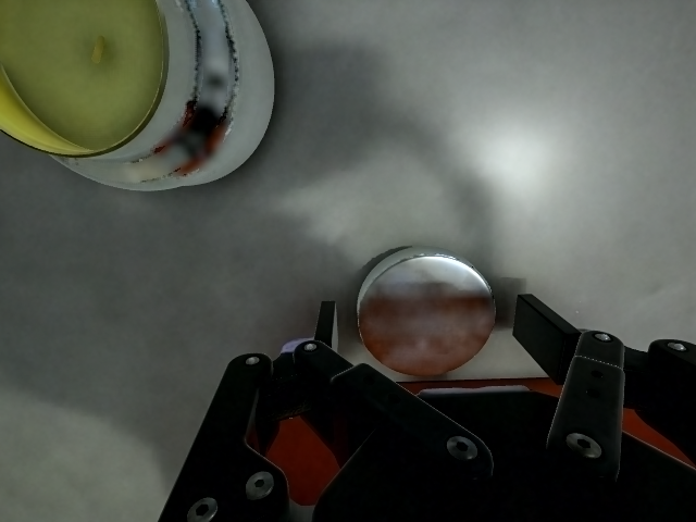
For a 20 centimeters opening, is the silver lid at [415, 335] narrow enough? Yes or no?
Yes
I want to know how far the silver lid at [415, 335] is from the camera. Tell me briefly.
15.7 centimeters, roughly.
